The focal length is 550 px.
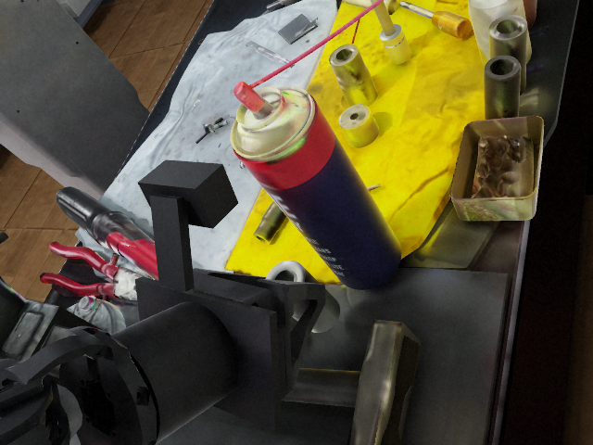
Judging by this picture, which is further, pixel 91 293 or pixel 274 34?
pixel 274 34

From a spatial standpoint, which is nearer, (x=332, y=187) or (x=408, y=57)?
(x=332, y=187)

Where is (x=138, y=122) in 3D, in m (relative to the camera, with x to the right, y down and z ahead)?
(-0.266, -0.168, 0.919)

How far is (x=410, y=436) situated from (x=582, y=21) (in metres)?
0.947

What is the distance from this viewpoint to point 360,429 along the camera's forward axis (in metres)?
0.331

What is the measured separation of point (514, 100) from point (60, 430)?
380 millimetres

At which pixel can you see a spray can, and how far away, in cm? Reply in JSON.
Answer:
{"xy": [309, 157], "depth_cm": 31.5}

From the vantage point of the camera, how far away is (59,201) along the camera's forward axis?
64.8cm

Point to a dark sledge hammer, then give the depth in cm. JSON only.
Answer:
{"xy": [370, 390], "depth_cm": 34.1}

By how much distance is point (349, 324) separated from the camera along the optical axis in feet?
1.411

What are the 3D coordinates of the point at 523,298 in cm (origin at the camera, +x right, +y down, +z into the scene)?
(45.0, 15.1, 108.0)

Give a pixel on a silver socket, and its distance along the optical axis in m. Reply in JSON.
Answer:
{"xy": [355, 87], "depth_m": 0.531}

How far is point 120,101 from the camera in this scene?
88.6 centimetres

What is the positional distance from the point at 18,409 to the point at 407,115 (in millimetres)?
415

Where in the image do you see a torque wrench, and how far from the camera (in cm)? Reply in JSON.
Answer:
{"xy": [91, 217], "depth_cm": 59.3}

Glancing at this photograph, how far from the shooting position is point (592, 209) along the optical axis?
1396 mm

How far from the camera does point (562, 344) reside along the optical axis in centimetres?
100.3

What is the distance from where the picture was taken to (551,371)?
98.6 centimetres

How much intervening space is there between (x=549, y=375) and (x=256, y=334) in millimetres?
882

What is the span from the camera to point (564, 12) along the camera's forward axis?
510mm

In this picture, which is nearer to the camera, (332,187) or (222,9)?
(332,187)

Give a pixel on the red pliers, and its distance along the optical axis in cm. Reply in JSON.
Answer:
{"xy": [125, 286], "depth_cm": 54.8}
